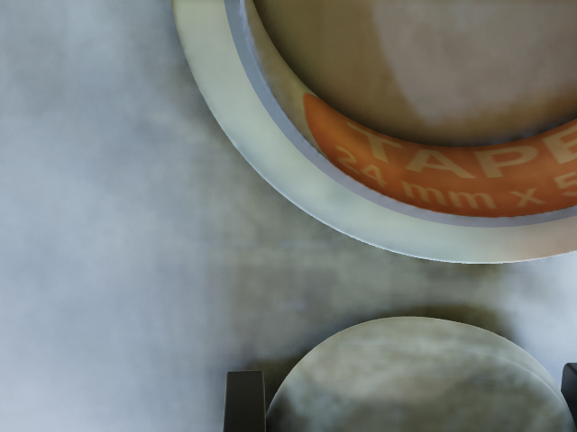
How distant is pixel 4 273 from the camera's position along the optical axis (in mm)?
152

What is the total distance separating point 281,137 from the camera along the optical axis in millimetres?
113

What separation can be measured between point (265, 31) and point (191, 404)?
82 mm

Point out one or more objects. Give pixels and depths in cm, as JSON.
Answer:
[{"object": "pale tape roll", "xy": [279, 129], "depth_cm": 11.3}]

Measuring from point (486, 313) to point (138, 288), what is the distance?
0.069 m

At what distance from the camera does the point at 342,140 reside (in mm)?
127

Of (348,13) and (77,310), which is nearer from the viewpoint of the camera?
(348,13)

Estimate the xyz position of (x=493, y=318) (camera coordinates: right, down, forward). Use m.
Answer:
(0.041, 0.021, 0.162)

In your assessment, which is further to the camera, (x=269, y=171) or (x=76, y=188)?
(x=76, y=188)

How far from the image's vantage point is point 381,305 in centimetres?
15.9

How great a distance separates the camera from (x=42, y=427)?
17.2cm

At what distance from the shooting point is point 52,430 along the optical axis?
0.565ft

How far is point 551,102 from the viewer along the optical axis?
139 mm

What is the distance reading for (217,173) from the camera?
0.143m

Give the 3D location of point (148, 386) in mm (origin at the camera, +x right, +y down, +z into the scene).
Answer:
(-29, 35, 167)

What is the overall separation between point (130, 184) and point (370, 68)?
0.047 metres

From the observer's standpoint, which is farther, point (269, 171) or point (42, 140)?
point (42, 140)
